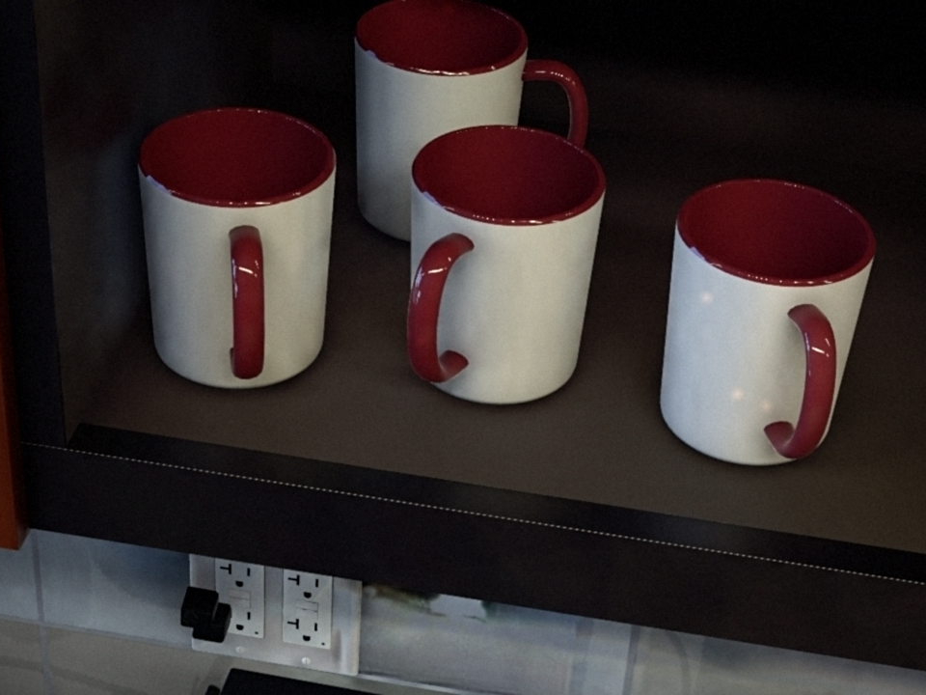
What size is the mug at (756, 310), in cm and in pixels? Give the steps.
True size ≈ 12.2 cm
Edges: (719, 459), (789, 181)
Size in pixels = √((789 - 719)² + (459 - 181)²) = 287 px
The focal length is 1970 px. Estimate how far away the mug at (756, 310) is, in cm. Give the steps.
Depth = focal length · true size / size in pixels = 1970 · 12.2 / 287 = 83.7 cm
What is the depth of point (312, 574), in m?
1.28
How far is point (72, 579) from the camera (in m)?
1.33
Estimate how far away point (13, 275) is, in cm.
76.1
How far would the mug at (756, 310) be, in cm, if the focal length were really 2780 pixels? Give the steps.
Depth = focal length · true size / size in pixels = 2780 · 12.2 / 287 = 118.2 cm
